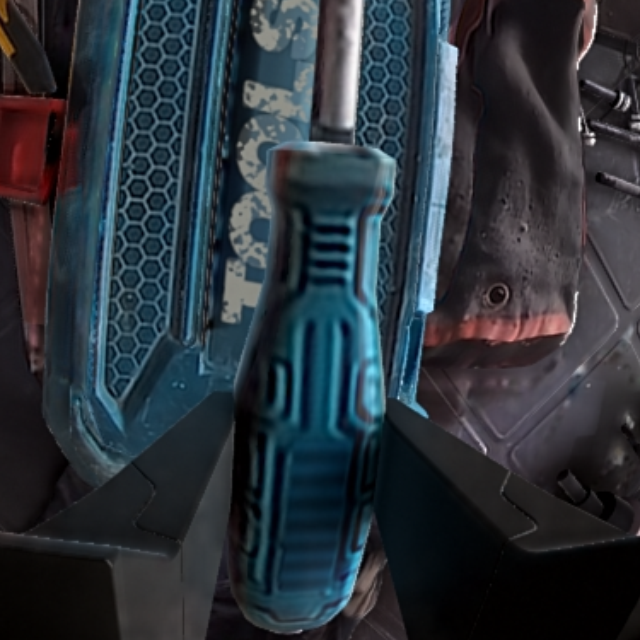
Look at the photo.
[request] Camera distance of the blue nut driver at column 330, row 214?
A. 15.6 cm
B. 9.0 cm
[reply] B.
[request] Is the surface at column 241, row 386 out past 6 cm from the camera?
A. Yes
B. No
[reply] A.
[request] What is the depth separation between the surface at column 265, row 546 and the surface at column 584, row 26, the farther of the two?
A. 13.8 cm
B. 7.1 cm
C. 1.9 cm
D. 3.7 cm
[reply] A.
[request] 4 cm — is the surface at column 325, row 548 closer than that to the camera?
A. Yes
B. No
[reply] B.
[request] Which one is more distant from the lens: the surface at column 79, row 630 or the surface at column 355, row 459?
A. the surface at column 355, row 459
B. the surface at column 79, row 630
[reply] A.
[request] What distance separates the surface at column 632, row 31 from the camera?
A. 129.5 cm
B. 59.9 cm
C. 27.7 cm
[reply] C.
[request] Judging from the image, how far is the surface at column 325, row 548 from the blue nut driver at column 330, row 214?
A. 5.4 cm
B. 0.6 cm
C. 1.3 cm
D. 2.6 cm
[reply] A.
